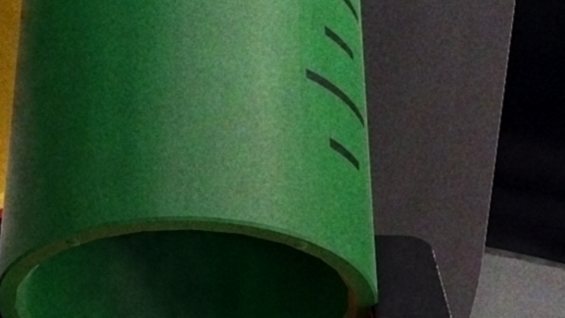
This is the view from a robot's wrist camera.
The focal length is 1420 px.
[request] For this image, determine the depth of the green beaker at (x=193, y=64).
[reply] 14.1 centimeters.
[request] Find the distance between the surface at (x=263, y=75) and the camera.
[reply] 14.3 centimeters.
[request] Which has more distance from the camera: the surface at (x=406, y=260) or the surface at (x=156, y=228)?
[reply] The surface at (x=406, y=260).
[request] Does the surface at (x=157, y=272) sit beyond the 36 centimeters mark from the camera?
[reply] No.
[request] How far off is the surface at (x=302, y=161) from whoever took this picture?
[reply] 14.0 centimeters.
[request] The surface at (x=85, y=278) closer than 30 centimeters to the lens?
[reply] Yes.
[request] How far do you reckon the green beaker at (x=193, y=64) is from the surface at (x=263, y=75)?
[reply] 0.7 centimeters.
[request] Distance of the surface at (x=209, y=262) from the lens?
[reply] 17.1 centimeters.
